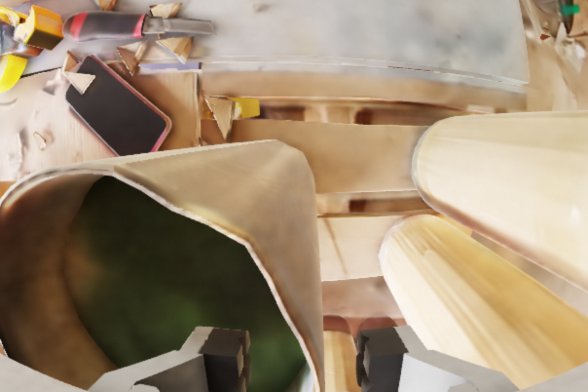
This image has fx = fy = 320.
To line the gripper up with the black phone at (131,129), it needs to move 8.2 inches left.
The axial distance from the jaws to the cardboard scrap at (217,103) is 10.9 inches.
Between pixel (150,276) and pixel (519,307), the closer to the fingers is pixel (150,276).
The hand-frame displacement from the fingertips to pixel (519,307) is 5.7 inches right, 1.5 inches down and 3.3 inches forward.
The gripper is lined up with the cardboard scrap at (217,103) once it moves 4.0 inches left and 5.3 inches up.
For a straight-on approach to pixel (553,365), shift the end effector 5.3 inches right and 2.0 inches down.
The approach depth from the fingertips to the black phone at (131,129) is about 10.2 inches.
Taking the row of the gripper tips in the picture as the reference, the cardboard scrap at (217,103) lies above it.
